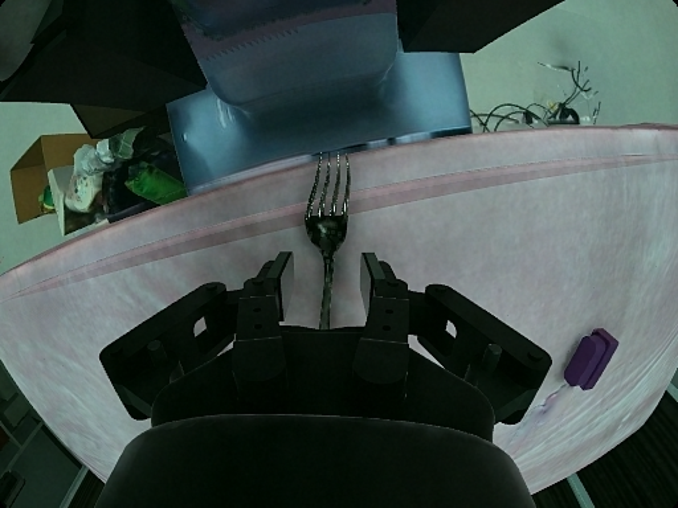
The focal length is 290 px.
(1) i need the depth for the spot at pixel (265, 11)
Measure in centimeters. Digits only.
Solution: 21.9
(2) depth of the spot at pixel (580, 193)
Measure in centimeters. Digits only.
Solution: 17.0
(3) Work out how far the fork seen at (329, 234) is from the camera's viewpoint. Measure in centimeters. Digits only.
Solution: 16.4
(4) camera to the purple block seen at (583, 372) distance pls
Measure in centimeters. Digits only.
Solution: 20.1
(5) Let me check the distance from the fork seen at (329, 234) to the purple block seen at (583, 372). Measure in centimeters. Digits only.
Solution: 28.6
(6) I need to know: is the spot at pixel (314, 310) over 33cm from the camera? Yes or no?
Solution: No
